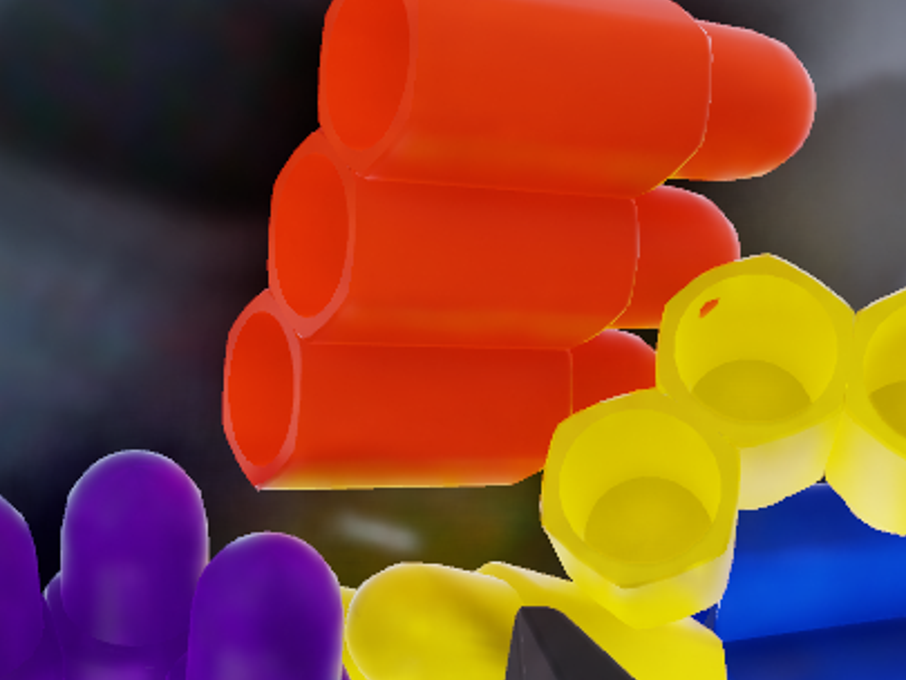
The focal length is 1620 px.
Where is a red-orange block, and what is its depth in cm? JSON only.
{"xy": [526, 209], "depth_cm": 11.8}
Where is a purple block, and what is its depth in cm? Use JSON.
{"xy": [195, 658], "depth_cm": 12.2}
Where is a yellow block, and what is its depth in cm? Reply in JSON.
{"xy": [746, 388], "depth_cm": 14.5}
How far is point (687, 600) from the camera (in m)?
0.13
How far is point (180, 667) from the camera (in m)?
0.13
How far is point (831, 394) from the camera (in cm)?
12.2
